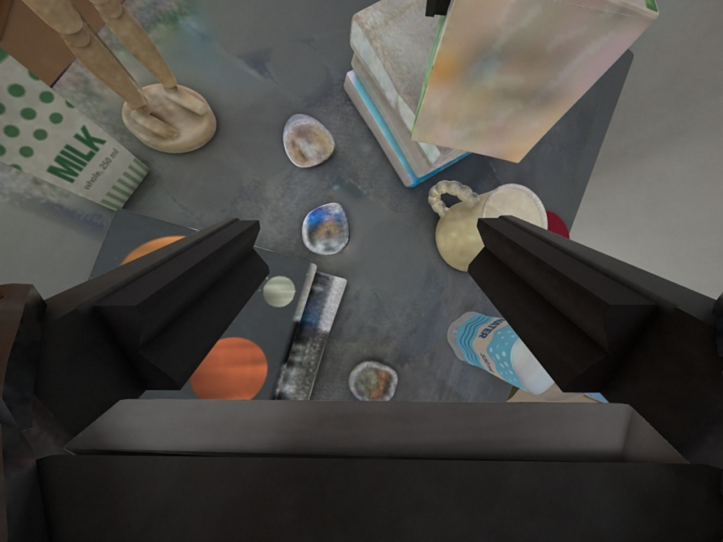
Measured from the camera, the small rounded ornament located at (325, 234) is 0.285 metres away.
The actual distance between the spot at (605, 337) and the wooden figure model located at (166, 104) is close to 0.349 metres.
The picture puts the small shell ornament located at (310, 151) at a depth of 0.284 metres.
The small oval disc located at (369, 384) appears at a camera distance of 0.287 metres.
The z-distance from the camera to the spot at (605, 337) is 0.043 metres.
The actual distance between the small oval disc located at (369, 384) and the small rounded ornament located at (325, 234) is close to 0.182 metres.
